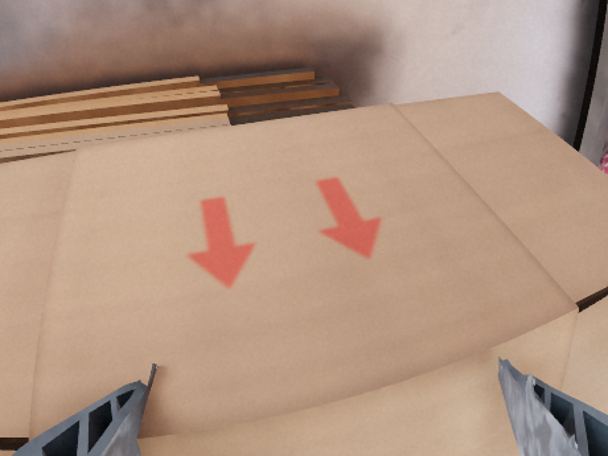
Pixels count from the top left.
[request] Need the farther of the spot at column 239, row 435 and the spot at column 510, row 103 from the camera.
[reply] the spot at column 510, row 103
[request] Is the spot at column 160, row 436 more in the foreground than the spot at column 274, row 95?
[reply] yes
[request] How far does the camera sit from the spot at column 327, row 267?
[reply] 133 mm
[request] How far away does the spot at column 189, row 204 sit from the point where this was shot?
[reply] 154 mm
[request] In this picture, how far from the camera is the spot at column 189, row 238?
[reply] 141 mm
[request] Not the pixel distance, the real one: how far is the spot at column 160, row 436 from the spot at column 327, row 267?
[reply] 64 mm
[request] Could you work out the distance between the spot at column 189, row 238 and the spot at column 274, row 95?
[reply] 110 mm
